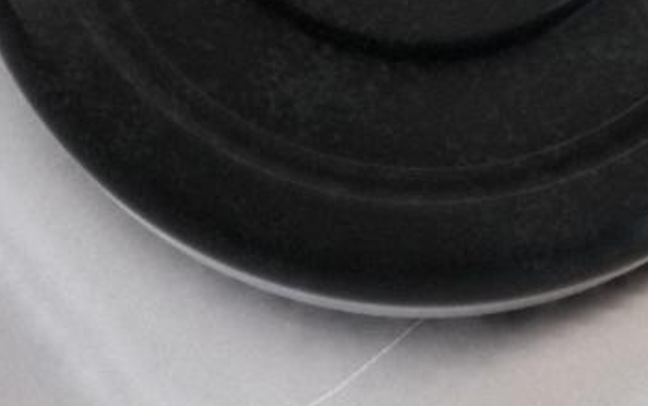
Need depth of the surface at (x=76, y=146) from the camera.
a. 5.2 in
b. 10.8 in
a
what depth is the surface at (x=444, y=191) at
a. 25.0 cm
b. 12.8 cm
b
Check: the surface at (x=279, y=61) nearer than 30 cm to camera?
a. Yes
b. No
a
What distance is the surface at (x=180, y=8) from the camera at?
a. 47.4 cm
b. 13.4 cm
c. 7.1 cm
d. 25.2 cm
b
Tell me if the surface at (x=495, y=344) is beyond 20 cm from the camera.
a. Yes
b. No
b
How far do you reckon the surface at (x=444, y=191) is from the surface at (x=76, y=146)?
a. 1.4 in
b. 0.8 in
a
